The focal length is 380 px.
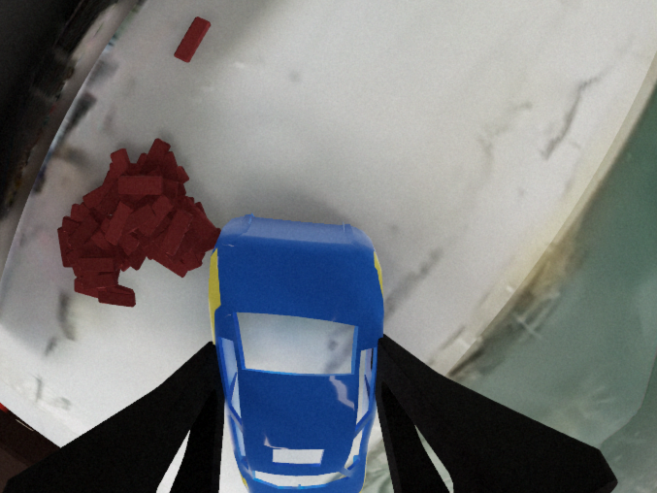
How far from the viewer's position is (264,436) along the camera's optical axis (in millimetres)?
97

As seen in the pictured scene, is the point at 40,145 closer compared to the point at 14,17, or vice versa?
the point at 14,17

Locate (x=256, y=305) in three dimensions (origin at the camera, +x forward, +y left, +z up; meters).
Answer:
(0.096, 0.019, -0.015)

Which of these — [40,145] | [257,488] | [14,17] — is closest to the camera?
[14,17]

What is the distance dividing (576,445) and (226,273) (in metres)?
0.086

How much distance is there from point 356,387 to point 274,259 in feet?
0.137

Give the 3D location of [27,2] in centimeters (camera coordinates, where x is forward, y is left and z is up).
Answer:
(6.1, 7.8, 6.5)

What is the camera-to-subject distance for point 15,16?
60 millimetres

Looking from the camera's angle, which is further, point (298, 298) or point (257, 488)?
point (257, 488)

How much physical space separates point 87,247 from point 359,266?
0.086 m

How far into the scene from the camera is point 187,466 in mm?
82

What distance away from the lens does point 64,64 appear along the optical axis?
8.1cm

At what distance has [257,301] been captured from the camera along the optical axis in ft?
0.314

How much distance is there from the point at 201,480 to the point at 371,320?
63 millimetres

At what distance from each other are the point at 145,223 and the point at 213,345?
0.041 m

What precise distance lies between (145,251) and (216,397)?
5.0 centimetres

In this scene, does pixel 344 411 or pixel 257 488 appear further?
pixel 257 488

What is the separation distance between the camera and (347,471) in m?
0.113

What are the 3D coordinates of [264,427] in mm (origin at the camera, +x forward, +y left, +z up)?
(96, 18, -51)

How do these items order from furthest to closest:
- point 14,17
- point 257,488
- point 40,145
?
point 257,488 → point 40,145 → point 14,17

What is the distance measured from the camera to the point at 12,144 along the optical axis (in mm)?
85

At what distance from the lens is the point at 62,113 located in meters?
0.094

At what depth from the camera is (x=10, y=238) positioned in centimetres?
10.1
